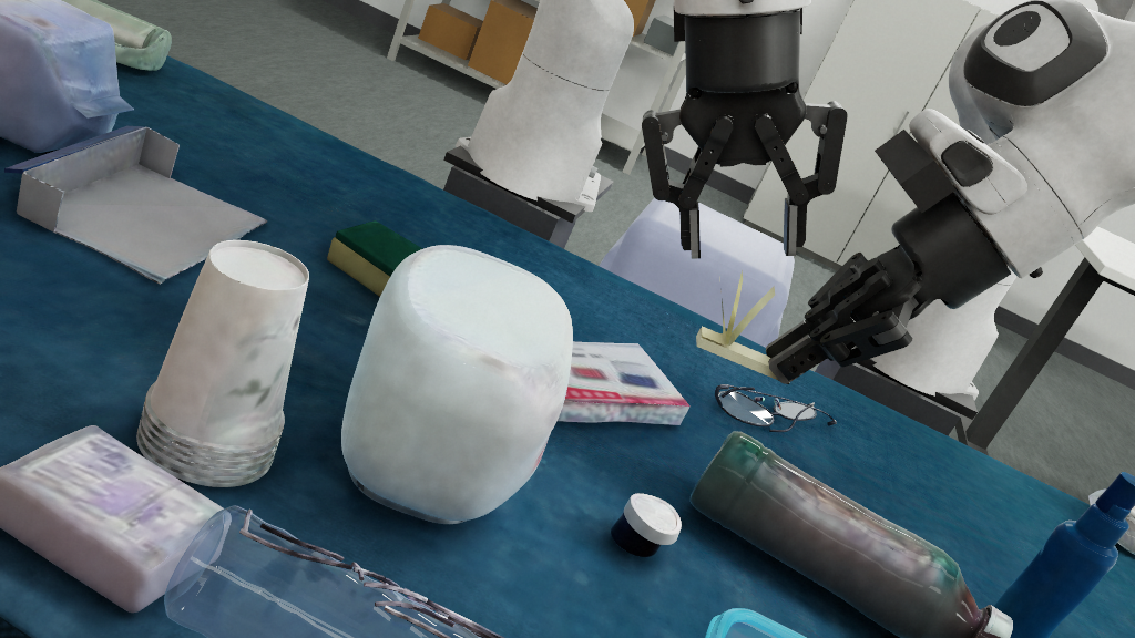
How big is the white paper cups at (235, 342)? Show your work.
Physical size ≈ 13.3 cm
Edge pixels: (192, 482), (266, 244)
Size in pixels = √((266 − 192)² + (482 − 244)²) = 249 px
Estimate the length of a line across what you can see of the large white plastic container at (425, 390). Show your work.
Physical size ≈ 11.3 cm
Edge pixels: (360, 355), (557, 420)
Size in pixels = √((557 − 360)² + (420 − 355)²) = 207 px
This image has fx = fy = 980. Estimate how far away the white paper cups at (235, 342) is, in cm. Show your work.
Depth = focal length × physical size ÷ size in pixels = 980 × 13.3 ÷ 249 = 52.3 cm
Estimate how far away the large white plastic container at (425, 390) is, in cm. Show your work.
Depth = focal length × physical size ÷ size in pixels = 980 × 11.3 ÷ 207 = 53.5 cm
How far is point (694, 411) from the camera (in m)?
0.836
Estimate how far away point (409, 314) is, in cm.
52.1
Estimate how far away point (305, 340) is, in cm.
69.4
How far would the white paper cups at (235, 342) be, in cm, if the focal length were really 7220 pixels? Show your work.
Depth = focal length × physical size ÷ size in pixels = 7220 × 13.3 ÷ 249 = 385.6 cm
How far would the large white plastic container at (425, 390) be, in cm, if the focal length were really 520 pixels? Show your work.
Depth = focal length × physical size ÷ size in pixels = 520 × 11.3 ÷ 207 = 28.4 cm
